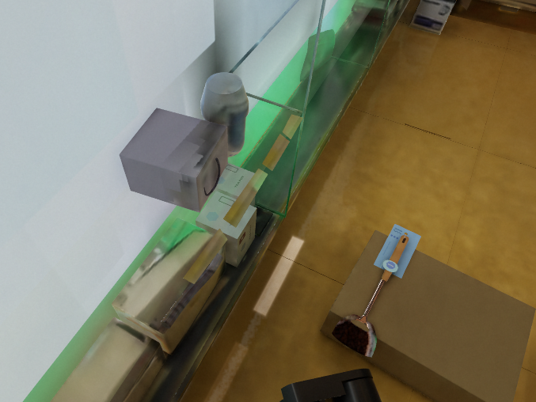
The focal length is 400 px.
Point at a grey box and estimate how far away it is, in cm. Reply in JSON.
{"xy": [150, 167], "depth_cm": 62.7}
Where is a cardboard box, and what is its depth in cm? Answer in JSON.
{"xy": [463, 317], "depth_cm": 99.0}
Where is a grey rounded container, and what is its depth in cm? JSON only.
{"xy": [218, 99], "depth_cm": 65.0}
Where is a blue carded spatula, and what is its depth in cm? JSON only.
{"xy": [393, 264], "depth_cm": 105.9}
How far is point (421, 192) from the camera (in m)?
1.417
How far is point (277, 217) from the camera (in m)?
1.111
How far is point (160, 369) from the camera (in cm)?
86.7
